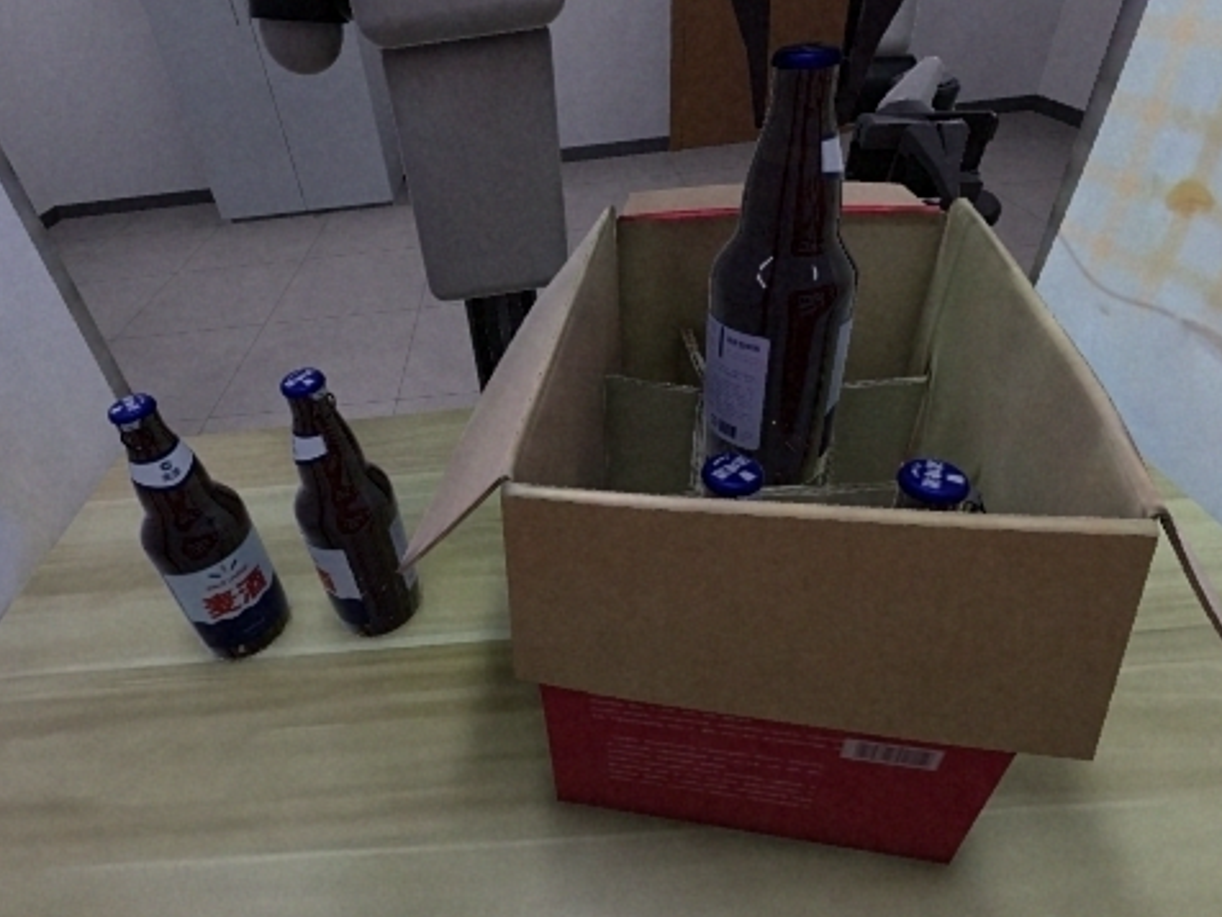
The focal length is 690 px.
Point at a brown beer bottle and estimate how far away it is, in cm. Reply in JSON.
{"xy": [809, 278], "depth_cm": 31.8}
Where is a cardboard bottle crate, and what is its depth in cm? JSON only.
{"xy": [886, 646], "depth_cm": 24.6}
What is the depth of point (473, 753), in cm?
45.6
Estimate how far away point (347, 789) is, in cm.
44.5
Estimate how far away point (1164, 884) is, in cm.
36.0
